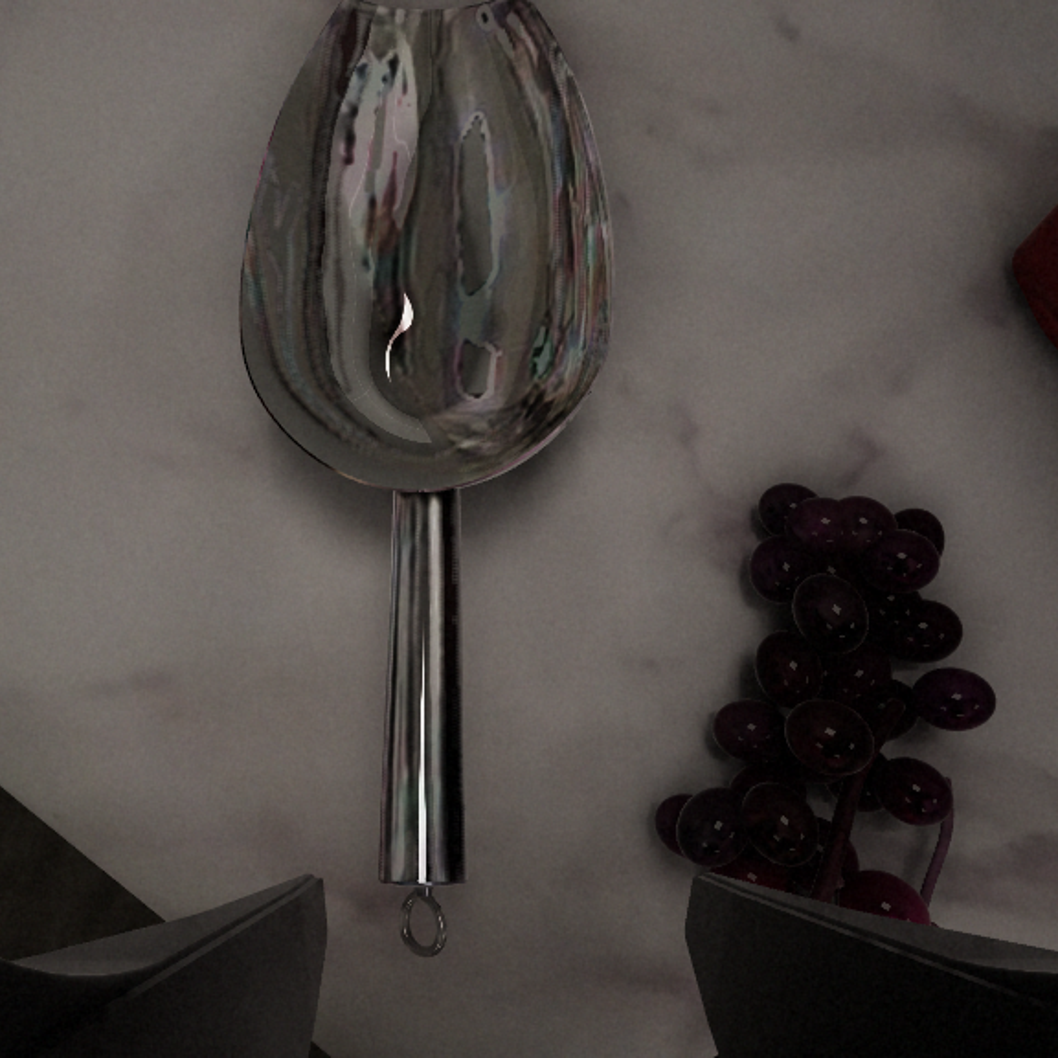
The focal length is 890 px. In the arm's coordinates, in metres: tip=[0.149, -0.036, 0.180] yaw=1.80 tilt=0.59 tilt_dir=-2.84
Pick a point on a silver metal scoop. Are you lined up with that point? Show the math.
Silver metal scoop: pixel (469, 340)
Where the gripper would land: (498, 753)
Error right in the image ≈ -0.009 m
Error up in the image ≈ 0.132 m
Image right, in the arm's axes = (cos(yaw), sin(yaw)) = (cos(1.80), sin(1.80)) = (-0.227, 0.974)
Image up, in the arm's axes = (-sin(yaw), cos(yaw)) = (-0.974, -0.227)
Move = error right × image right + error up × image up = -0.009 × (-0.227, 0.974) + 0.132 × (-0.974, -0.227) = (-0.127, -0.039) m
Goal = tip + move = (0.149, -0.036) + (-0.127, -0.039) = (0.022, -0.075) m
Length of the move = √((-0.127)² + (-0.039)²) = 0.133 m
Lined up (within 0.02 m)? 0.133 ≥ 0.02, so no
